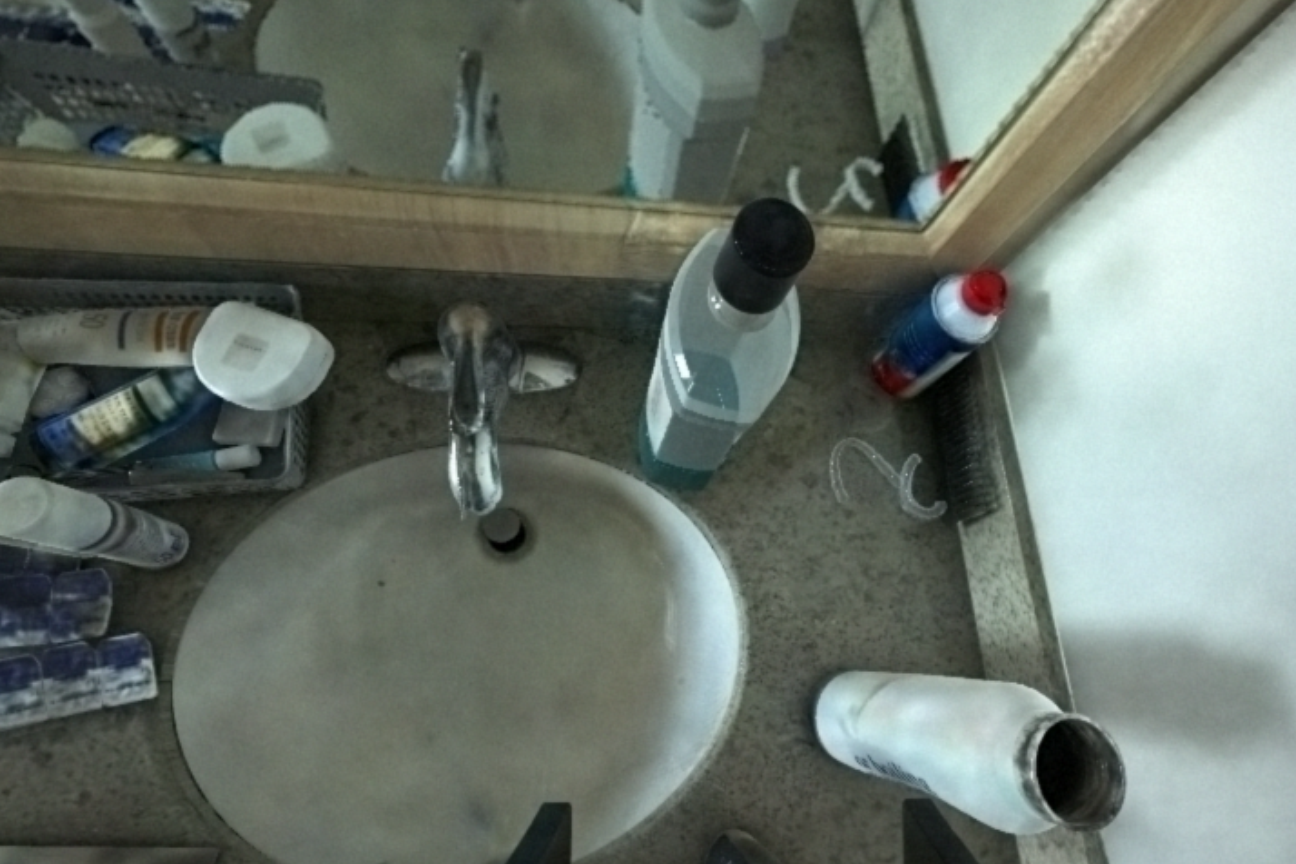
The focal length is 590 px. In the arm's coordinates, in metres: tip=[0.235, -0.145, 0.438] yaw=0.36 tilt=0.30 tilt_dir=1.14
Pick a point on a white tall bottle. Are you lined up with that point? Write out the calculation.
White tall bottle: at (1006, 732)
Going straight down, the gripper lands at: (628, 702)
Error right in the image ≈ 0.159 m
Error up in the image ≈ 0.008 m, ignoring height (the point only appears below the landing spot because of the viewpoint)
Image right, in the arm's axes = (cos(yaw), sin(yaw)) = (cos(0.36), sin(0.36)) = (0.936, 0.352)
Image up, in the arm's axes = (-sin(yaw), cos(yaw)) = (-0.352, 0.936)
Move = error right × image right + error up × image up = 0.159 × (0.936, 0.352) + 0.008 × (-0.352, 0.936) = (0.146, 0.063) m
Goal = tip + move = (0.235, -0.145) + (0.146, 0.063) = (0.381, -0.082) m
Distance to move = √(0.146² + 0.063²) = 0.159 m
Lined up (within 0.02 m)? 0.159 ≥ 0.02, so no
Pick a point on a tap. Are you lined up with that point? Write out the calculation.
Tap: at (476, 340)
Going straight down, the gripper lands at: (628, 702)
Error right in the image ≈ -0.129 m
Error up in the image ≈ 0.255 m
Image right, in the arm's axes = (cos(yaw), sin(yaw)) = (cos(0.36), sin(0.36)) = (0.936, 0.352)
Image up, in the arm's axes = (-sin(yaw), cos(yaw)) = (-0.352, 0.936)
Move = error right × image right + error up × image up = -0.129 × (0.936, 0.352) + 0.255 × (-0.352, 0.936) = (-0.211, 0.193) m
Goal = tip + move = (0.235, -0.145) + (-0.211, 0.193) = (0.024, 0.048) m
Distance to move = √((-0.211)² + 0.193²) = 0.286 m
Lined up (within 0.02 m)? 0.286 ≥ 0.02, so no
